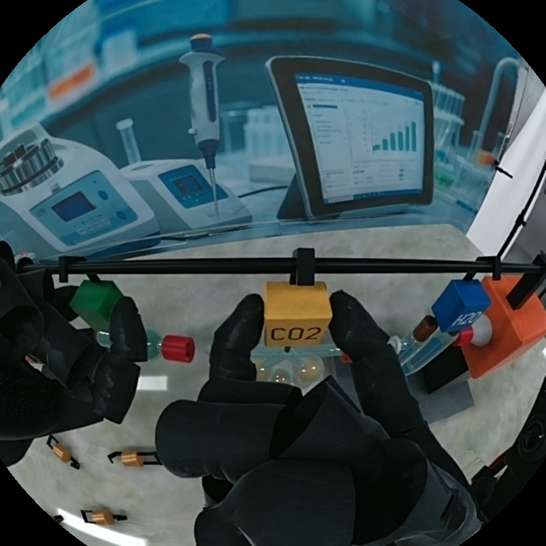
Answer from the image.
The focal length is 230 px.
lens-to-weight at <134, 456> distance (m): 0.156
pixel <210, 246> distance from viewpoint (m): 0.432
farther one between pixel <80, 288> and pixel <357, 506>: pixel <80, 288>
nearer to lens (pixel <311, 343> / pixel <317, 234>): pixel <311, 343>
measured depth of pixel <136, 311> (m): 0.099
